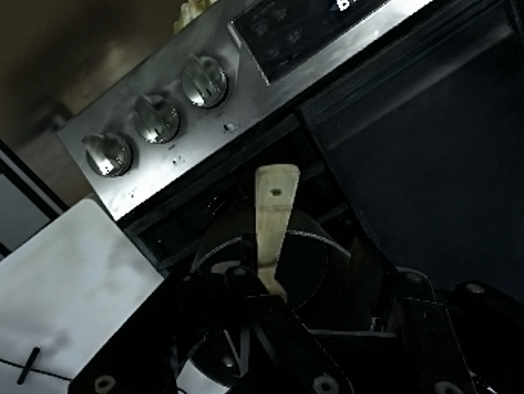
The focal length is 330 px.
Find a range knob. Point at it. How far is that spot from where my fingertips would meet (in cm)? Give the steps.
Where the fingertips would meet: pixel (302, 251), depth ≈ 16.9 cm
Range knob: pixel (109, 164), depth ≈ 37.5 cm
Forward = object depth − fingertip depth = 37.5 − 16.9 = 20.6 cm
Right of the fingertips ≈ -17.5 cm
Down from the fingertips ≈ -9.0 cm
Distance = √(forward² + right² + down²) = √(20.6² + (-17.5)² + (-9.0)²) = 28.5 cm
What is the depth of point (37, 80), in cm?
119.0
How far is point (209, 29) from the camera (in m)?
0.374
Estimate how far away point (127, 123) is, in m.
0.406
